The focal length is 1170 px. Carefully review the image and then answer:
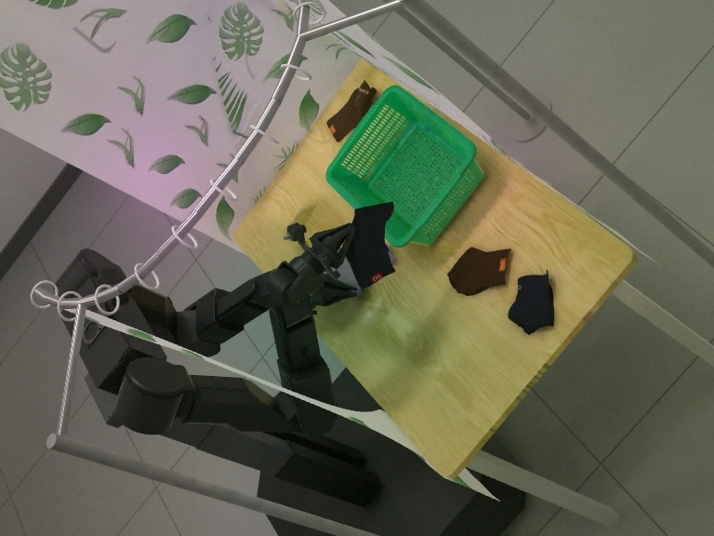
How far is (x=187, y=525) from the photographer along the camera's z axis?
386.1 cm

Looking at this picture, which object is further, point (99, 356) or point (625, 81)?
point (625, 81)

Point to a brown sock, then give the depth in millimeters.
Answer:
(470, 274), 2484 millimeters

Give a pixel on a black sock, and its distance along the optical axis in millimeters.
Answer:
[362,252], 2395 millimeters

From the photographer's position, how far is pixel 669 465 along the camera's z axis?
9.372 feet

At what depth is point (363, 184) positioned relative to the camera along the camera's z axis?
278.0 centimetres

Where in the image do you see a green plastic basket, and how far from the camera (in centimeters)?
(400, 234), 257.4 centimeters

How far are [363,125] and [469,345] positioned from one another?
1.997ft

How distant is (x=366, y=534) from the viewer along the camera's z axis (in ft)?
6.962

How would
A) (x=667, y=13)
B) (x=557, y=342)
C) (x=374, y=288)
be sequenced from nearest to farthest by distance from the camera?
1. (x=557, y=342)
2. (x=374, y=288)
3. (x=667, y=13)

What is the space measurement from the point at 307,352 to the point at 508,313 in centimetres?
41.8

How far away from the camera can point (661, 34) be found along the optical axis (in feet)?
10.959

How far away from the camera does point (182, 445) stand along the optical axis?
401.7 cm

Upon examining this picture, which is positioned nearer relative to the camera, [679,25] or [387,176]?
[387,176]

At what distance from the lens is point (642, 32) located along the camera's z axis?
11.111 feet

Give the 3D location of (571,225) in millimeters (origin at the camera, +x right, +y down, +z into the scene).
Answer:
(434, -86, 2375)

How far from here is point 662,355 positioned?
2.976 meters

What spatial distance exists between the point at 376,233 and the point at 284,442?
710 millimetres

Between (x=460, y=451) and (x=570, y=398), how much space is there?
83.4 centimetres

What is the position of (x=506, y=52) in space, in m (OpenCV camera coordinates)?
(0.471, -0.680, 3.705)
